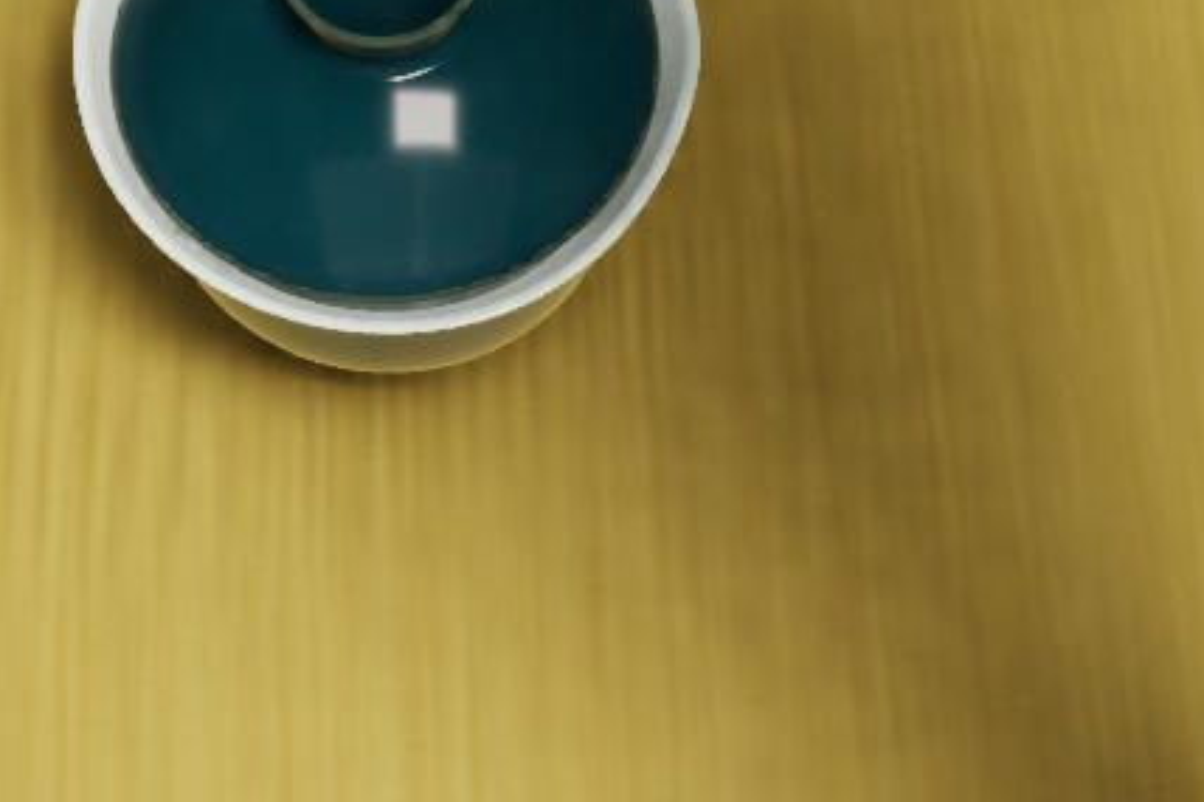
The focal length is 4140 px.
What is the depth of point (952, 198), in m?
0.603
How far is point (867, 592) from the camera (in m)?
0.571
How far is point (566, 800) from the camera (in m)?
0.555
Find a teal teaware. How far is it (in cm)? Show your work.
Position in the image: (333, 122)
Edge pixels: (110, 64), (661, 64)
Span in pixels = 661 - 110 = 551 px
Physical span ~ 7.4 cm
Depth = focal length * physical span / span in pixels = 4140 * 7.4 / 551 = 55.6 cm
